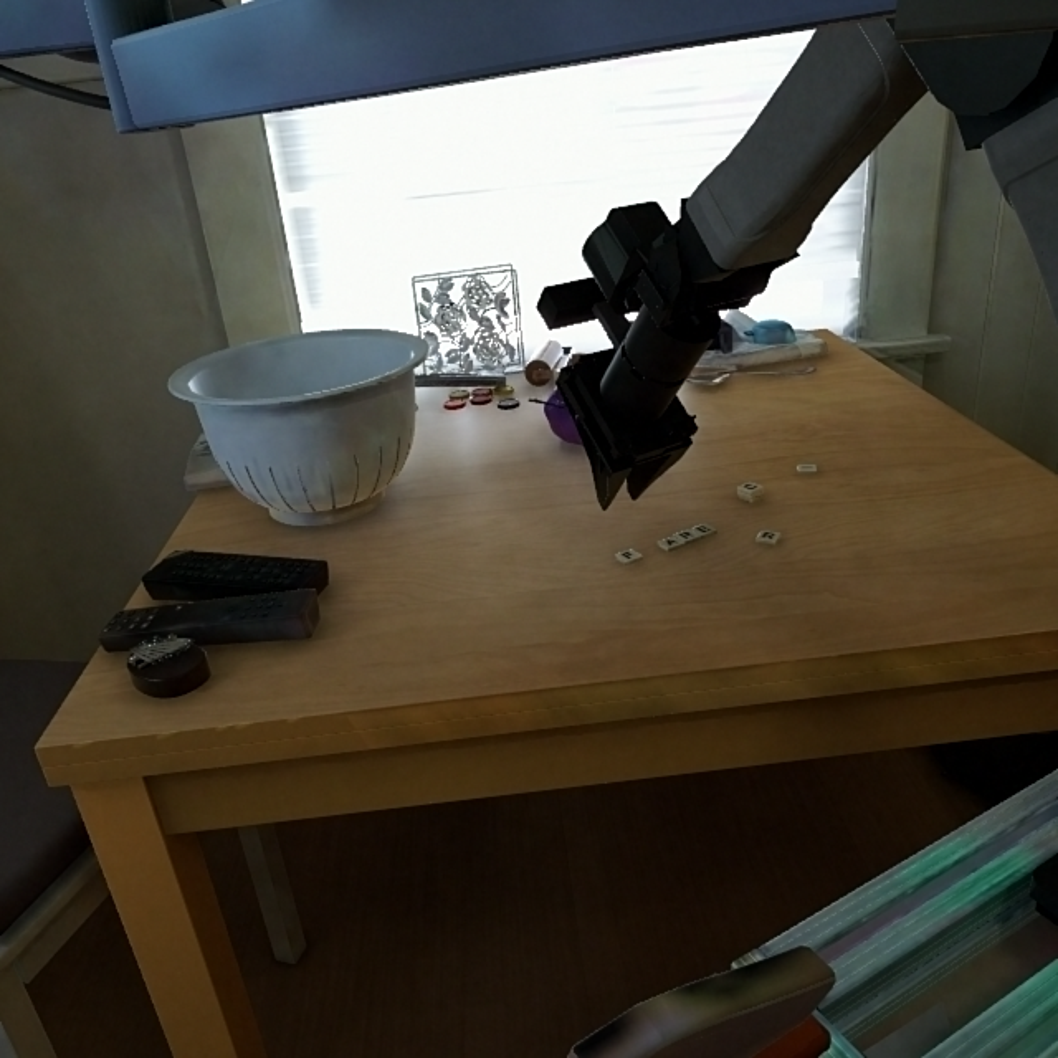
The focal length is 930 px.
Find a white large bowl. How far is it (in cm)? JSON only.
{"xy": [273, 389], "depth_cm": 106.0}
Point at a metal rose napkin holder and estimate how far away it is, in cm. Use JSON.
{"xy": [488, 364], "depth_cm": 140.4}
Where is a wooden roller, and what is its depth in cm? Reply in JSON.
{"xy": [541, 369], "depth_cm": 133.3}
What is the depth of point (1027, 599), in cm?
72.0
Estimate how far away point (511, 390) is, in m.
1.324
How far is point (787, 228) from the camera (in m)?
0.558
